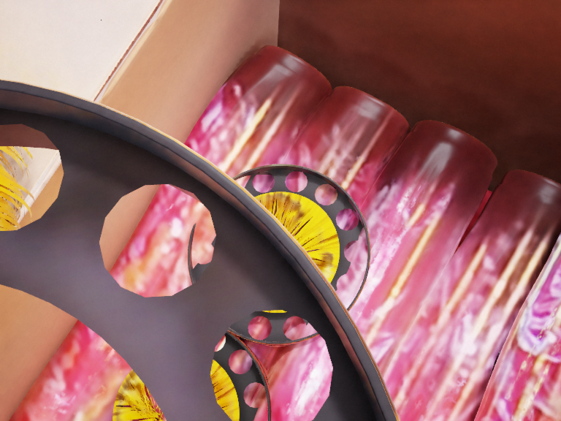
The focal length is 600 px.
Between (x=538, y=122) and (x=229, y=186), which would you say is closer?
(x=229, y=186)

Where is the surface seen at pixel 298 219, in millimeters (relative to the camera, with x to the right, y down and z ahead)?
(16, 8, 531)

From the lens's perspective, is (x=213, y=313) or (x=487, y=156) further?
(x=487, y=156)

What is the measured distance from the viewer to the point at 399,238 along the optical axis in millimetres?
516

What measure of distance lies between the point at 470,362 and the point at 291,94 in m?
0.29

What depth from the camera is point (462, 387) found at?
0.49m

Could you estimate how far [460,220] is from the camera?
53.5 cm

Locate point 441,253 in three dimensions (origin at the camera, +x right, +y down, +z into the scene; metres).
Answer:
(0.142, 0.038, 0.531)

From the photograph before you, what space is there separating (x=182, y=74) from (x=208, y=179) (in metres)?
0.37

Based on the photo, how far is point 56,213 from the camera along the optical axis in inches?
4.21

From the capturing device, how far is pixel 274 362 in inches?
20.52

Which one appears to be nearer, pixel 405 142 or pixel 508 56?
pixel 508 56

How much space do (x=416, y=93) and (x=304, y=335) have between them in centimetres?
28.7

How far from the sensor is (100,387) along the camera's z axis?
0.51 metres

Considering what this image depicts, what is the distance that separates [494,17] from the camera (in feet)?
1.54

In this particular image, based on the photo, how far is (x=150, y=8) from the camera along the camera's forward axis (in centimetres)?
35.7

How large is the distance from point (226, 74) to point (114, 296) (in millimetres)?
498

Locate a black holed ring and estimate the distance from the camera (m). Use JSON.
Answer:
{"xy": [192, 316], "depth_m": 0.103}
